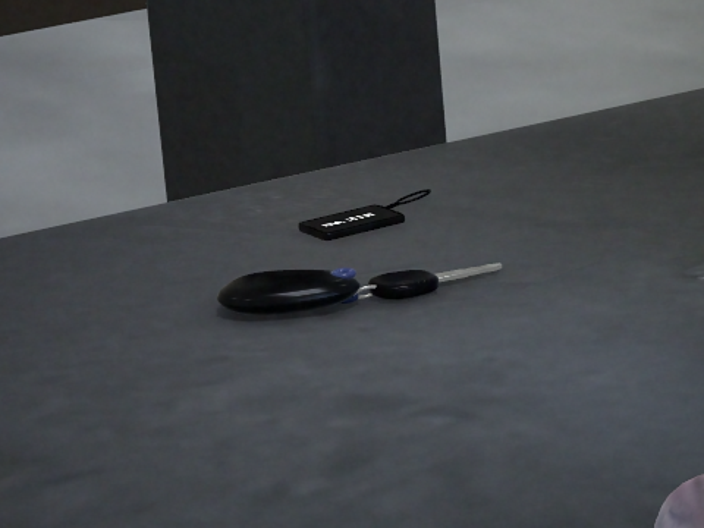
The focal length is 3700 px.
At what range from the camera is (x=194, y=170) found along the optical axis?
210.1 centimetres

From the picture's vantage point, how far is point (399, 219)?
1.799 m

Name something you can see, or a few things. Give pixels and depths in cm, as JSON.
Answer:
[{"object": "key tag", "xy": [330, 226], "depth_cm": 179.2}, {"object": "black fob", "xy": [250, 291], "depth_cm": 166.4}]

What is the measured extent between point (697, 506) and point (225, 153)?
102.8 centimetres

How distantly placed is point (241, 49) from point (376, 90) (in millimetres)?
81

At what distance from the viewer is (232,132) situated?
2077 mm

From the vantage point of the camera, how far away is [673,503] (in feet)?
3.565

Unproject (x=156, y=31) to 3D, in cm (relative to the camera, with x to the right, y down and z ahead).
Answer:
(-11.1, -13.1, 209.0)

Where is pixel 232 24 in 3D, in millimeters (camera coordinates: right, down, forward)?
(-66, -133, 2055)

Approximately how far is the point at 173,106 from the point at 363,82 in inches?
4.43

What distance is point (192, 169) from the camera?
2102 mm

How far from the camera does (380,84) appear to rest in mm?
2078

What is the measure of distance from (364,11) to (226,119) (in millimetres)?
99

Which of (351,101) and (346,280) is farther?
(351,101)

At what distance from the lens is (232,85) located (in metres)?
2.067

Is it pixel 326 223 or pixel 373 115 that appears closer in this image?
pixel 326 223

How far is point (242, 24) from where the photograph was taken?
2.050m

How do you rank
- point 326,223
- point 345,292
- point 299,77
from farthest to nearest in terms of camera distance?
1. point 299,77
2. point 326,223
3. point 345,292
